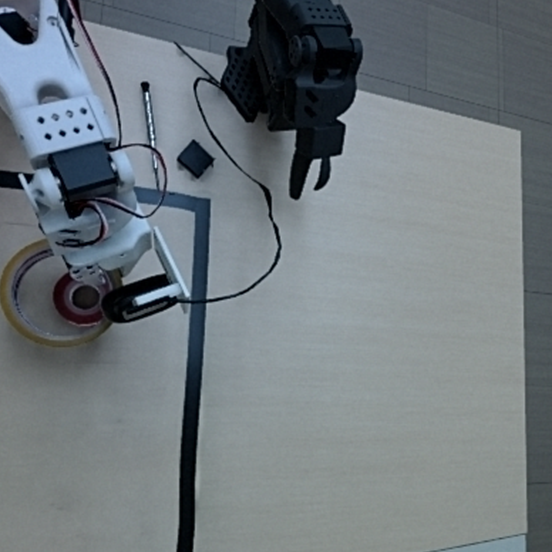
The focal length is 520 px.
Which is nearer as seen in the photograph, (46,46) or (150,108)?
(46,46)

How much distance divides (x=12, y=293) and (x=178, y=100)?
0.285 meters

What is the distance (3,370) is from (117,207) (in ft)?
0.854

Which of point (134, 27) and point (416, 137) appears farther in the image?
point (134, 27)

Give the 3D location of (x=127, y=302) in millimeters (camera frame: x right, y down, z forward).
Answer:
(-117, 22, 434)

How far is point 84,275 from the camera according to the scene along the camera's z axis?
420mm

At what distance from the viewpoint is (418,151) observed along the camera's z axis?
27.41 inches

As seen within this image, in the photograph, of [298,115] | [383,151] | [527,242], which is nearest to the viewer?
[298,115]

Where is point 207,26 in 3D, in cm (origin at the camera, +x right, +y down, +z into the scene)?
(-17.6, -65.9, 146.0)

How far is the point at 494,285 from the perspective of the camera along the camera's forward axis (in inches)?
27.34

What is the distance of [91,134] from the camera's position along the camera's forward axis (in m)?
0.344

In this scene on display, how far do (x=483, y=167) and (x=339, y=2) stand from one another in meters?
1.090

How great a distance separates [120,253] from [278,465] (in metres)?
0.305

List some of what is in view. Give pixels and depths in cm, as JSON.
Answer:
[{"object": "large yellow tape roll", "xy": [17, 271], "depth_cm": 46.7}]

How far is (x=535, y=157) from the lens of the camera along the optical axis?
1.704 metres

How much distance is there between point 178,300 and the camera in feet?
1.323

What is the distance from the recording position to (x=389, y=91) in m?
1.584

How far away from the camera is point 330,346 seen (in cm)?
61.7
